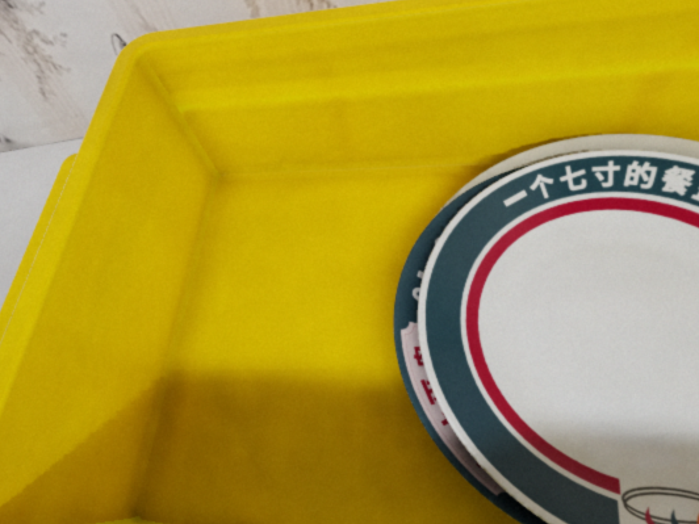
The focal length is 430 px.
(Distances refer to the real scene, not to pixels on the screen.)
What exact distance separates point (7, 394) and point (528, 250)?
0.760 feet

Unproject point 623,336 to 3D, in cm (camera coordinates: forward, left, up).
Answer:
(19.7, -12.1, -3.4)

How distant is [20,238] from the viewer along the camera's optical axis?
1.006 ft

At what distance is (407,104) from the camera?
239 mm

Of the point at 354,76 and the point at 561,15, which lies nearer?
the point at 561,15

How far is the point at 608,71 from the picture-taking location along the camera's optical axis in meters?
0.22

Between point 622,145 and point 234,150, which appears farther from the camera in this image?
point 234,150

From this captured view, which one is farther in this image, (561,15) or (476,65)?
(476,65)

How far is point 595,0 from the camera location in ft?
0.62

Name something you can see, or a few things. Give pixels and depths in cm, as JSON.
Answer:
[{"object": "white plate", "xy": [689, 309], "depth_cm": 20.0}]

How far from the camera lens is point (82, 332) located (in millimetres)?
174

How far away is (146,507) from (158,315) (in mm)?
100

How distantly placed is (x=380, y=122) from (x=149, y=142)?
0.13 m

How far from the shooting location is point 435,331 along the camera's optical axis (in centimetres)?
19.5

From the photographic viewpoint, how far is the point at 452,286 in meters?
0.21

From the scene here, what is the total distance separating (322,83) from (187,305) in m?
0.15

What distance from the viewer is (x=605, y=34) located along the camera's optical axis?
201 mm

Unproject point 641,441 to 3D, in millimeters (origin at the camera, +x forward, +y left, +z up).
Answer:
(175, -117, -73)
